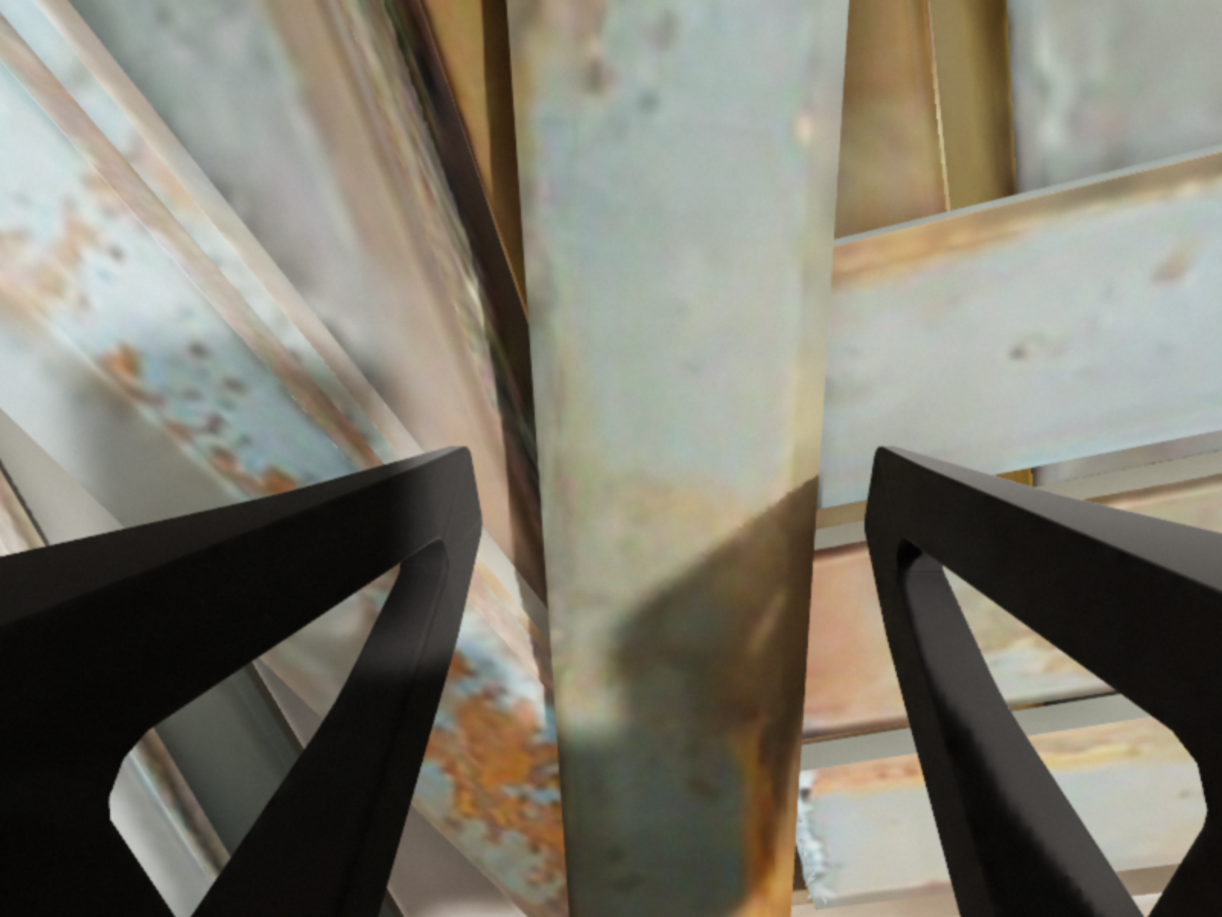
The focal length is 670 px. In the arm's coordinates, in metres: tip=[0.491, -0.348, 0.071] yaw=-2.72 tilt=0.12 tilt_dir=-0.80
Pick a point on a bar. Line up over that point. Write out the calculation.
Bar: pixel (69, 35)
Where the gripper would land: (674, 475)
Gap right in the image: about -0.084 m
Gap up in the image: about 0.060 m
Image right, in the arm's axes = (cos(yaw), sin(yaw)) = (cos(-2.72), sin(-2.72)) = (-0.912, -0.409)
Image up, in the arm's axes = (-sin(yaw), cos(yaw)) = (0.409, -0.912)
Move = gap right * image right + gap up * image up = -0.084 * (-0.912, -0.409) + 0.060 * (0.409, -0.912) = (0.101, -0.020) m
Target = tip + move = (0.491, -0.348) + (0.101, -0.020) = (0.592, -0.368) m
Length of the move = sqrt(0.101^2 + (-0.020)^2) = 0.103 m
Already lined up (within 0.02 m)? 0.103 >= 0.02, so no
